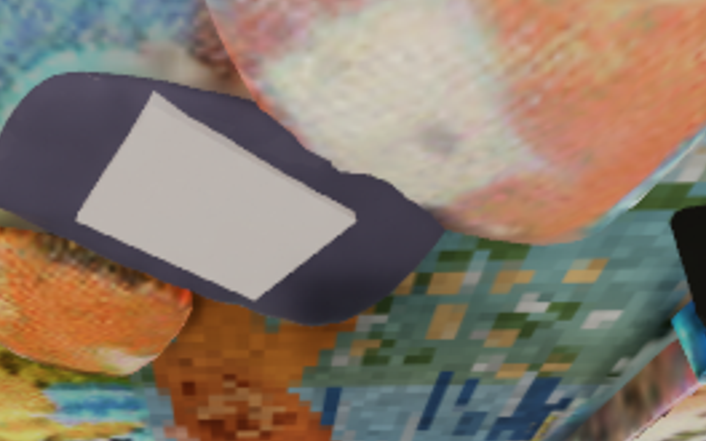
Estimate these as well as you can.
far object point (611, 148) vs point (199, 338) ... point (199, 338)
camera depth of the dark purple-grey block at (180, 223) ... 6 cm
point (148, 279) or point (544, 407) farther away ... point (544, 407)
dist the dark purple-grey block at (180, 223) to point (223, 394) ... 5 cm
point (223, 394) distance from viewpoint ... 10 cm
measured depth of point (180, 380) ... 10 cm
point (295, 223) camera range ... 6 cm
